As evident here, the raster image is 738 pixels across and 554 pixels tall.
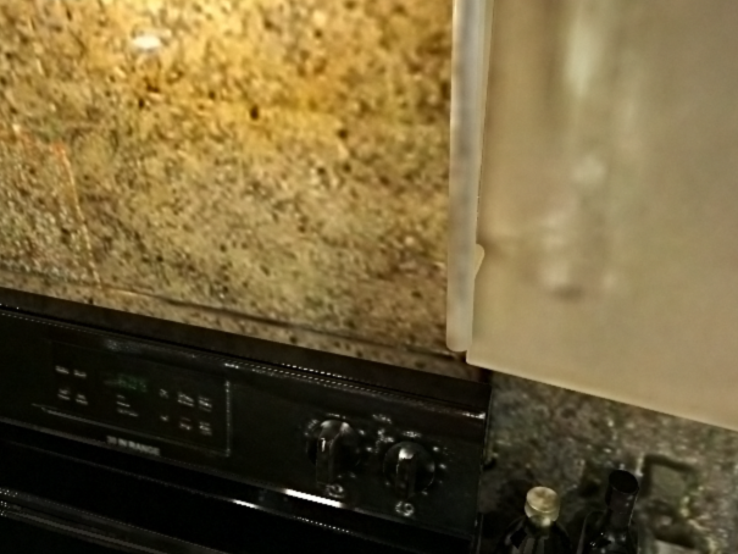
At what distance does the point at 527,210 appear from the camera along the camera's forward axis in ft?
1.110

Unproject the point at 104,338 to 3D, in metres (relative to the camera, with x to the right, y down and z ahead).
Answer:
(-0.277, 0.064, 0.824)

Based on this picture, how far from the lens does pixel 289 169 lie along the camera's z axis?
740 millimetres

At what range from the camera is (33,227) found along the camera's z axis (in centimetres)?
89.1

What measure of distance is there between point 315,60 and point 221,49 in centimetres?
9.0

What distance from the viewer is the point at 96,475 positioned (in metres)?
0.938

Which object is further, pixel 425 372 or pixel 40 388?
pixel 40 388

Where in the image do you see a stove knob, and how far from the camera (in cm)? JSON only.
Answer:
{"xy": [328, 459], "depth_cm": 74.3}

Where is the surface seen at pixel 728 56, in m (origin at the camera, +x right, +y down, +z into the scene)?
(0.128, -0.078, 0.280)

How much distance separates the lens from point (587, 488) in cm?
83.1

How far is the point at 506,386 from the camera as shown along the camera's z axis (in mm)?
794

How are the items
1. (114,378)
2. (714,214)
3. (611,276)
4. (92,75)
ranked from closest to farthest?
(714,214), (611,276), (92,75), (114,378)

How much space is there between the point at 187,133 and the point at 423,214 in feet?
0.795

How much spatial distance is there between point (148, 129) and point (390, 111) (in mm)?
253

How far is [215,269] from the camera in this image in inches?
32.91

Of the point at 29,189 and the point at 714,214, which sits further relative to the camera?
the point at 29,189

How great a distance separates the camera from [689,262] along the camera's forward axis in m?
0.326

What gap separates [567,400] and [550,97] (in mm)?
522
